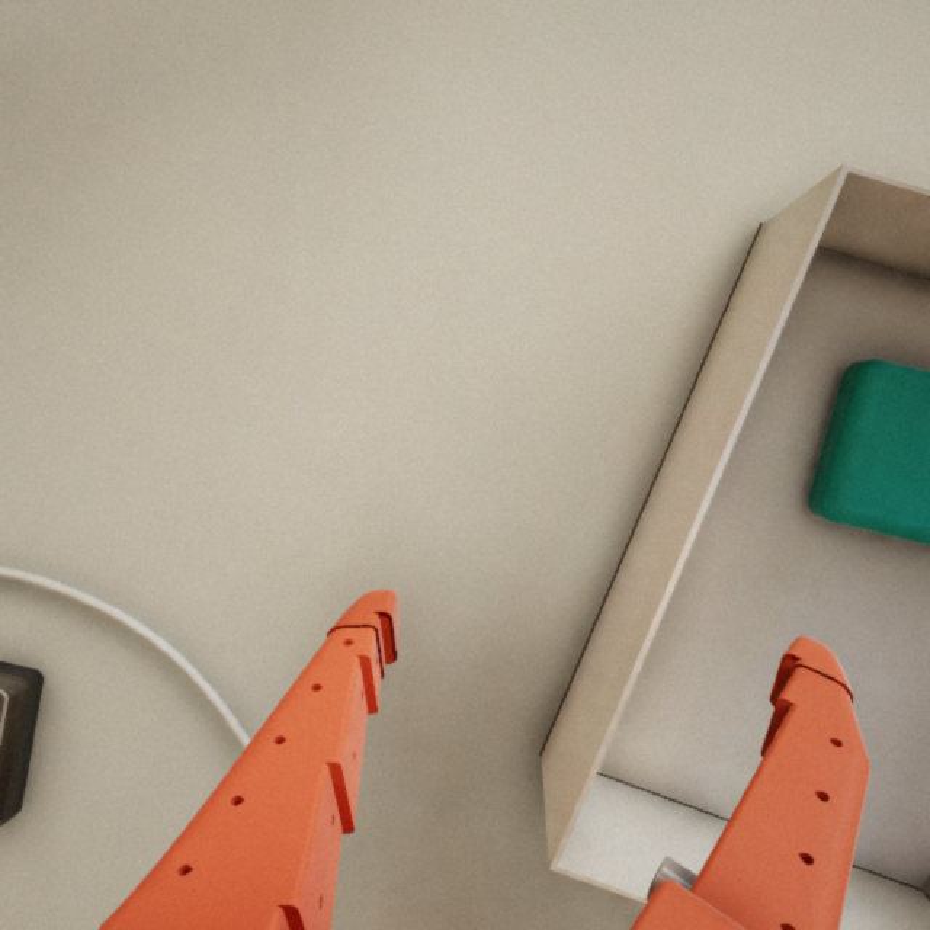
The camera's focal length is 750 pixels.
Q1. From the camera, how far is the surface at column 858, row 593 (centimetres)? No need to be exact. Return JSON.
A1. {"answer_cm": 20}

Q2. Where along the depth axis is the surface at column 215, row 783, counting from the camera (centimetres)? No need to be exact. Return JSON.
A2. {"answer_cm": 22}

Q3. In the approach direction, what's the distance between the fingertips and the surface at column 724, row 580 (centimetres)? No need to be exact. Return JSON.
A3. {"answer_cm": 5}

